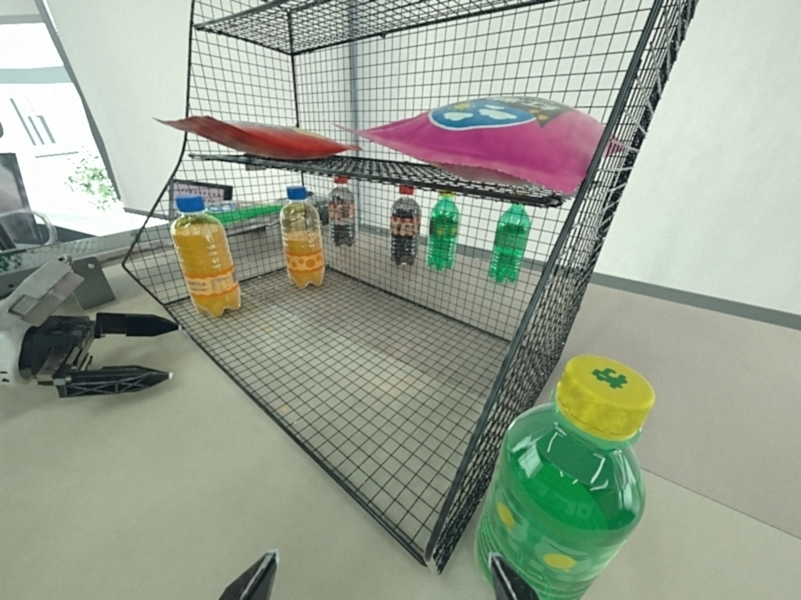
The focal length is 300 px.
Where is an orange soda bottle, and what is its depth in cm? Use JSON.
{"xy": [303, 219], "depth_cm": 46.6}
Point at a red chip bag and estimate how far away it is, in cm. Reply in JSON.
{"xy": [238, 137], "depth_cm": 32.4}
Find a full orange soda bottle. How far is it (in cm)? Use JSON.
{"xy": [212, 285], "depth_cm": 40.8}
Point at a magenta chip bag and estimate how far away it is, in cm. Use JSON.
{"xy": [465, 129], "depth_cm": 16.9}
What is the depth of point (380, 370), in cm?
34.9
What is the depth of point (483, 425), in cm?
13.7
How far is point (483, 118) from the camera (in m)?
0.173
